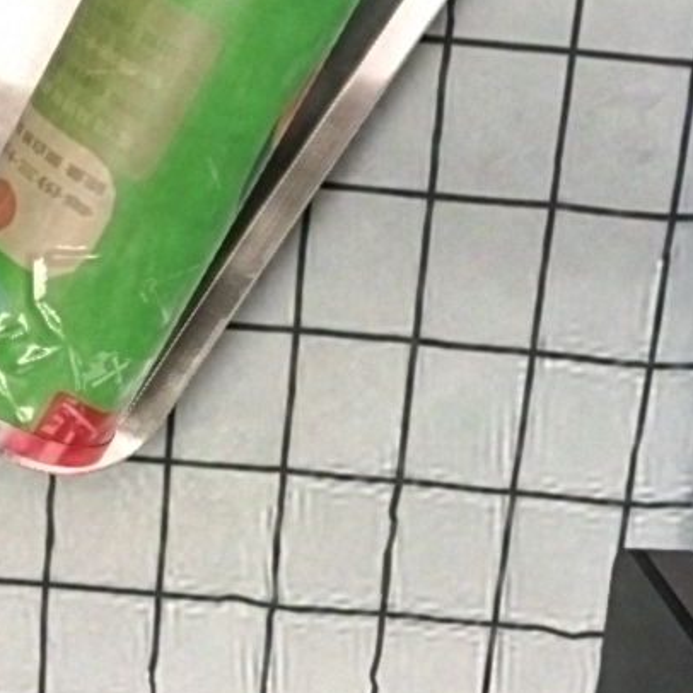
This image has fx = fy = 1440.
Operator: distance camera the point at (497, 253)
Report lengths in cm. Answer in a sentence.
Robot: It's 45.0 cm away.
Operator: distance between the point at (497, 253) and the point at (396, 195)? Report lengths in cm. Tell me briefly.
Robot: About 3.6 cm apart.
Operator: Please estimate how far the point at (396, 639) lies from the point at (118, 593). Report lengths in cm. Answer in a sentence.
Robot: The distance is about 9.4 cm.
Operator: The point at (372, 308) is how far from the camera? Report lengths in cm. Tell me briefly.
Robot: 45.3 cm, roughly.
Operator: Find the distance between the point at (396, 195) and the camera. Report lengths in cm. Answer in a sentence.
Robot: It's roughly 44.4 cm from the lens.
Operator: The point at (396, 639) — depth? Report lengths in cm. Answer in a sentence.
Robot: It's roughly 48.6 cm from the lens.
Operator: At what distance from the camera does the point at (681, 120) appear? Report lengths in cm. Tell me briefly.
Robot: Roughly 44.2 cm from the viewpoint.
